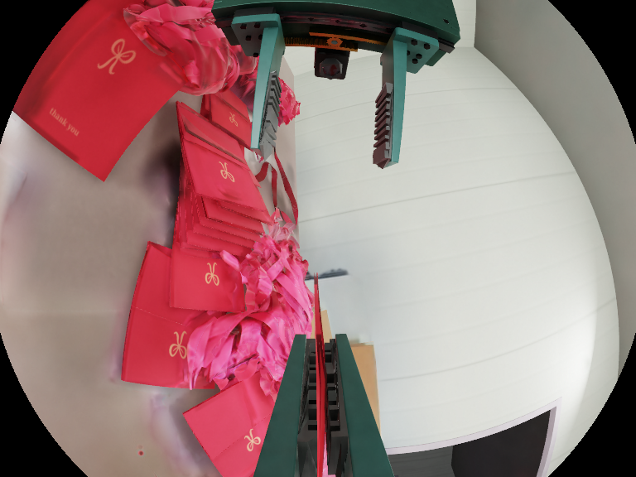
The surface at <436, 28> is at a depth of 8 centimeters.
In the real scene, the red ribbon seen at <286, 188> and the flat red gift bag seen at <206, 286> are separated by 41 centimeters, point to point.
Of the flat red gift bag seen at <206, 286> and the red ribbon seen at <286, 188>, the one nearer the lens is the flat red gift bag.
